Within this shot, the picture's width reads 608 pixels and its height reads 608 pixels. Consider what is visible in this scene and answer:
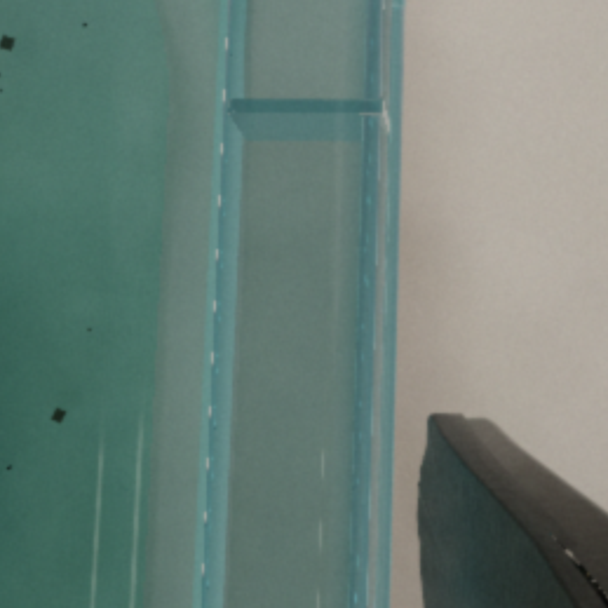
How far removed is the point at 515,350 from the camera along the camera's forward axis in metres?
0.228

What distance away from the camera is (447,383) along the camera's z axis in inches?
9.01

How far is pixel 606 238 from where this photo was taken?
9.01 inches

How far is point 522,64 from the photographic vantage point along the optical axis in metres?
0.233

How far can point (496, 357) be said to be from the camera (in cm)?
22.9

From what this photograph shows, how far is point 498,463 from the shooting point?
13.0 cm

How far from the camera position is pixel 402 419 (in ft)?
0.751
